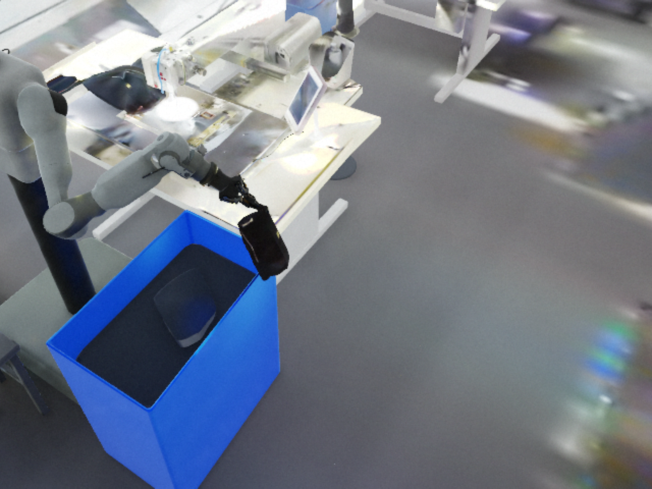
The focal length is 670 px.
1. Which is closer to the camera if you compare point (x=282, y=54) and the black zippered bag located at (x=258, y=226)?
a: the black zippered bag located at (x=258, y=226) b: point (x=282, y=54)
a
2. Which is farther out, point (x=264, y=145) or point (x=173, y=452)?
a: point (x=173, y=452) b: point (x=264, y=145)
b
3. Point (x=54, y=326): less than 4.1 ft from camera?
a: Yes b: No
b
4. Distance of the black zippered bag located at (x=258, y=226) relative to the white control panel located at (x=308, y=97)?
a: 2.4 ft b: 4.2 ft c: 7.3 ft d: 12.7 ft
a
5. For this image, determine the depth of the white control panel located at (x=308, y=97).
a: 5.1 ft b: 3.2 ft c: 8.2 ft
c
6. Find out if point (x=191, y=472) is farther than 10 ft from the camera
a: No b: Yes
a
